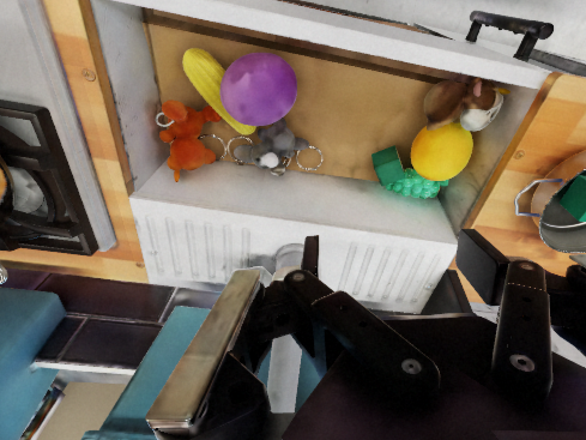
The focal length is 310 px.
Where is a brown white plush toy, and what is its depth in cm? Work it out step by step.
Position in the image: (488, 96)
Opposite edges: (467, 86), (467, 130)
Apparent size = 130 − 86 = 44 px
Real size ≈ 3.7 cm
Distance from the camera = focal length × real size / apparent size = 310 × 3.7 / 44 = 26.1 cm
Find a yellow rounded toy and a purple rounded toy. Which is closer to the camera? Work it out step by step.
Yellow rounded toy: at (435, 152), depth ≈ 29.6 cm
Purple rounded toy: at (248, 96), depth ≈ 25.9 cm
Compare the depths: 25.9 < 29.6
Answer: purple rounded toy
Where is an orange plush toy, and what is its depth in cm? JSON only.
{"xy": [187, 119], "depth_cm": 30.5}
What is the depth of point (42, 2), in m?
0.195
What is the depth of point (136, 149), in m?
0.283
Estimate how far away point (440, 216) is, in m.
0.358
